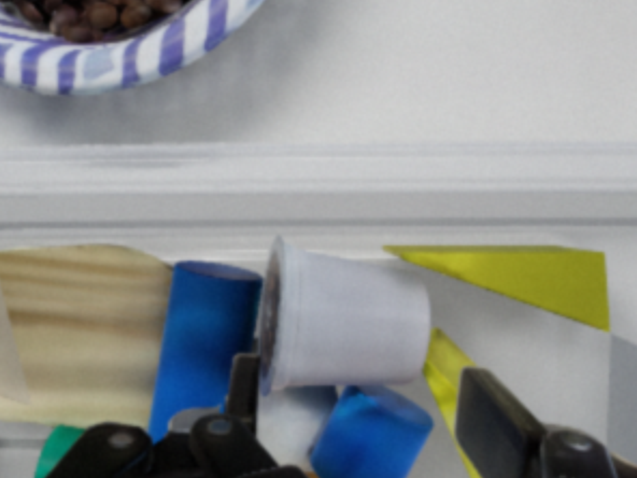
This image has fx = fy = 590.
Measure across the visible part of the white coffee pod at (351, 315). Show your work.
Actual size ~ 5.2 cm
Opposite edges: (260, 315), (429, 315)
Size in the image = 429 - 260 = 169 px
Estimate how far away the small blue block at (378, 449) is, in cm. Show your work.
Actual size ~ 2.9 cm
Opposite edges: (327, 424), (412, 467)
Size in the image = sqrt((412 - 327)**2 + (467 - 424)**2) = 95 px
Depth = focal length * actual size / size in the image = 590 * 2.9 / 95 = 18.0 cm
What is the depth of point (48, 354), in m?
0.202
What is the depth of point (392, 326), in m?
0.166
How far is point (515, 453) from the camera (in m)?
0.130
